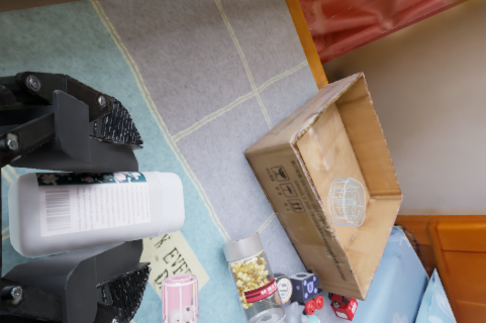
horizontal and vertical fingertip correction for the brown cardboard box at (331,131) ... right by 197 millimeters, then up by 114 millimeters
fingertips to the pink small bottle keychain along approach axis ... 56 millimeters
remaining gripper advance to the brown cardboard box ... 297 millimeters
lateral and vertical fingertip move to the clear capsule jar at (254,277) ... right by 74 millimeters, then down by 75 millimeters
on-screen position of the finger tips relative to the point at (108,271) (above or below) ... above
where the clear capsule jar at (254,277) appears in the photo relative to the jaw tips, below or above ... below
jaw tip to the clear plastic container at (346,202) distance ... 316 millimeters
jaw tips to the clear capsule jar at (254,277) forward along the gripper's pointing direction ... 100 millimeters
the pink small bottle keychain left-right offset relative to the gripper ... right by 11 millimeters
